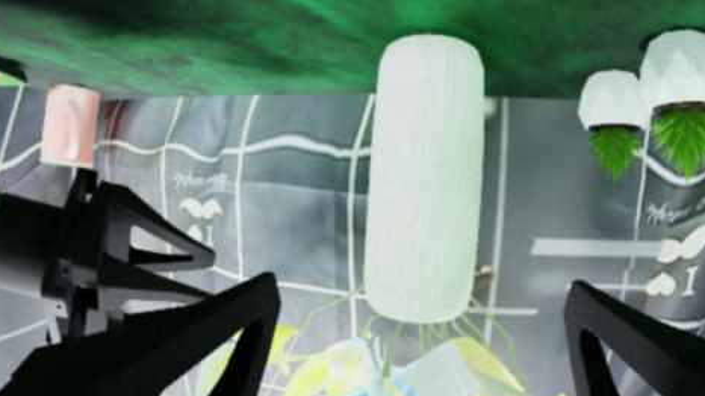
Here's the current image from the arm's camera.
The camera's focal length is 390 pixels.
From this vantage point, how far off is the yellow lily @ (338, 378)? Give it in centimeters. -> Approx. 26.1 cm.
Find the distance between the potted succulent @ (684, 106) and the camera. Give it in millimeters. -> Approx. 176 mm.
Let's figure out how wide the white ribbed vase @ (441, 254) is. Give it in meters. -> Approx. 0.071 m.
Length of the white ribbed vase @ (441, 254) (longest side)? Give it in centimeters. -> Approx. 17.7 cm.
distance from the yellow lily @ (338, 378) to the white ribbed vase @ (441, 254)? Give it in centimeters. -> Approx. 14.4 cm.
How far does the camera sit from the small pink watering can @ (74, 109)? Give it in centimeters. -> Approx. 40.9 cm.
